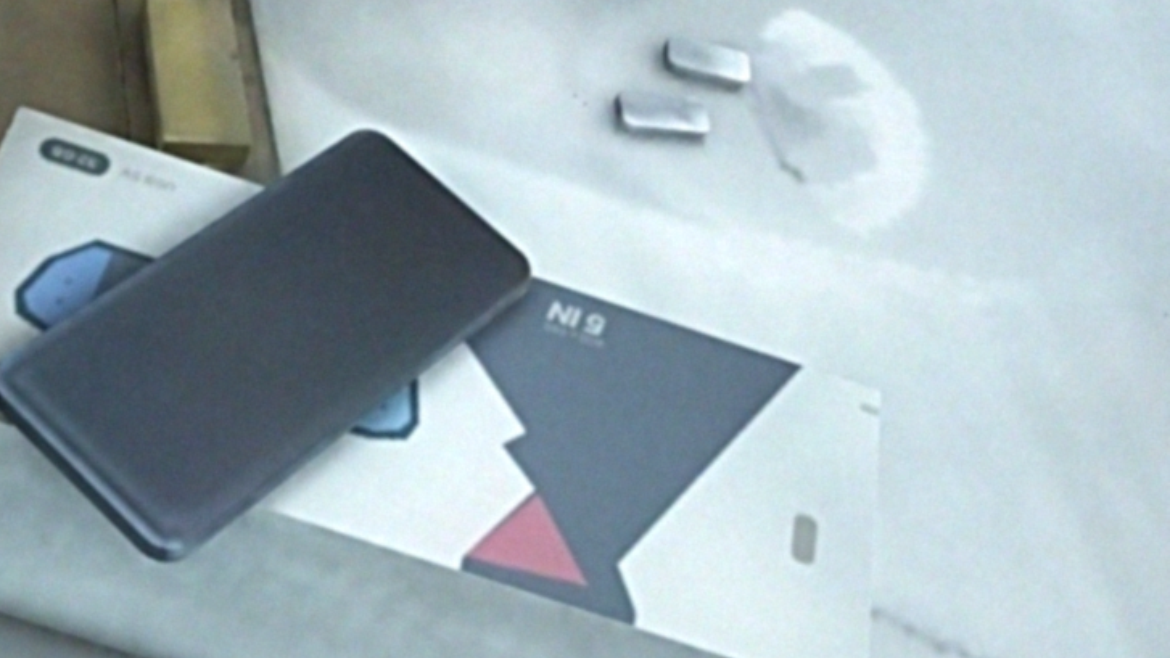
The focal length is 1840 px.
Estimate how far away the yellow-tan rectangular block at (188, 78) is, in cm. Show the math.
Physical size ≈ 3.5 cm
Endpoints: (150, 83), (241, 72)
Size in pixels = √((241 − 150)² + (83 − 72)²) = 92 px
Distance from the camera = focal length × physical size / size in pixels = 1840 × 3.5 / 92 = 70.0 cm
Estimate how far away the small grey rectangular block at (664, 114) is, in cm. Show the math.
Physical size ≈ 3.9 cm
Endpoints: (615, 110), (708, 119)
Size in pixels = √((708 − 615)² + (119 − 110)²) = 93 px
Distance from the camera = focal length × physical size / size in pixels = 1840 × 3.9 / 93 = 77.2 cm
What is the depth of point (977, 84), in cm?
80.2
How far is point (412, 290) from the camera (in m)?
0.52
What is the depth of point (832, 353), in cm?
68.9
